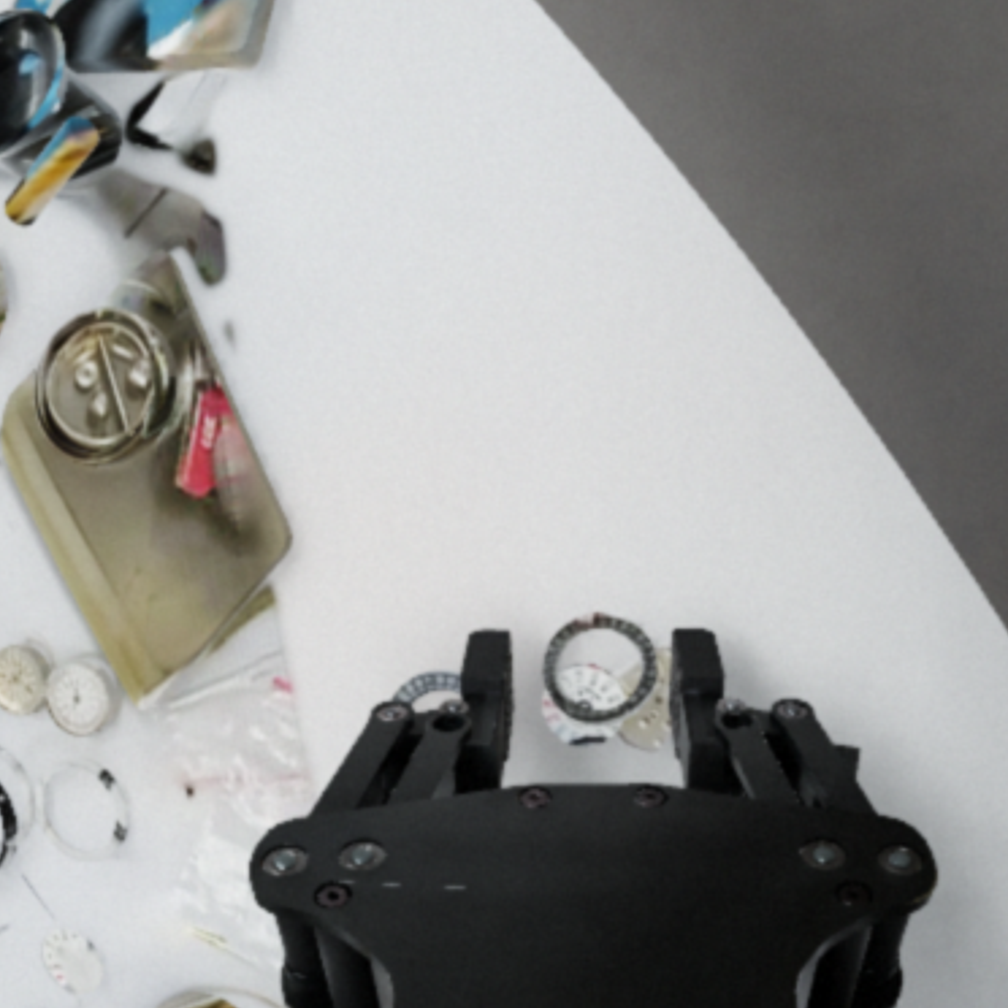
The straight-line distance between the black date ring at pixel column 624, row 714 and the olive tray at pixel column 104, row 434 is 12.6 centimeters.
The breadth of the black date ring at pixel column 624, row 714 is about 2.3 centimeters.
